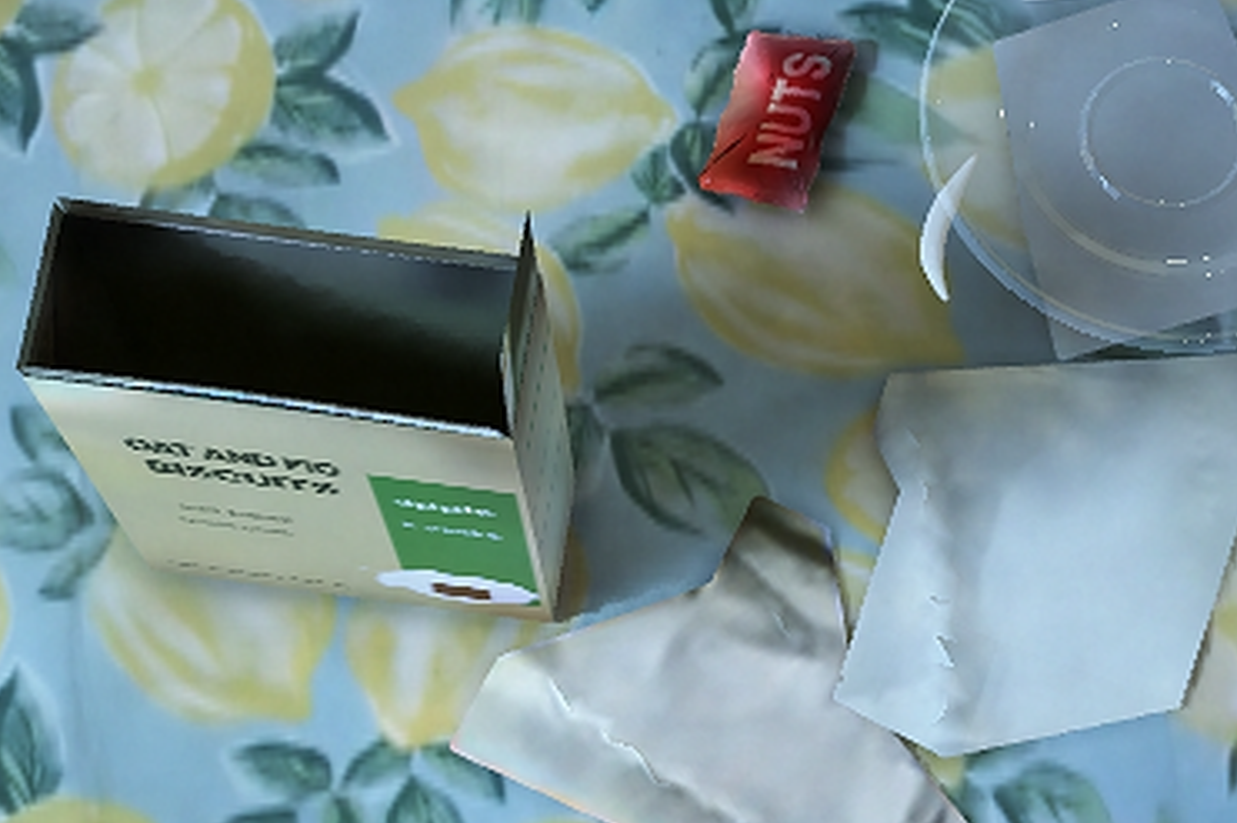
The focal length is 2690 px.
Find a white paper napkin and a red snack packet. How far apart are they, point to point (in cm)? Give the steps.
White paper napkin: pixel (1111, 544), depth: about 87.5 cm
Red snack packet: pixel (801, 91), depth: about 91.5 cm
Offset in the image plane: about 18.3 cm
Depth offset = 91.5 - 87.5 = 4.0 cm
Distance = sqrt(offset in the image plane^2 + depth offset^2) = sqrt(18.3^2 + 4.0^2) = 18.7 cm
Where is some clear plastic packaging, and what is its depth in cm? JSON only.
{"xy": [1151, 84], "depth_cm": 93.0}
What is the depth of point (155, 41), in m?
0.929
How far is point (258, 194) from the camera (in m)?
0.911
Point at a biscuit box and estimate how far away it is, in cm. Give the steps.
Position in the image: (221, 461)
Edges: (40, 400), (566, 419)
Span in the image = sqrt((566 - 40)^2 + (419 - 400)^2) = 526 px
Real span: about 14.9 cm
Distance = focal length * real span / span in the image = 2690 * 14.9 / 526 = 76.2 cm
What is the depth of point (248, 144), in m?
0.918
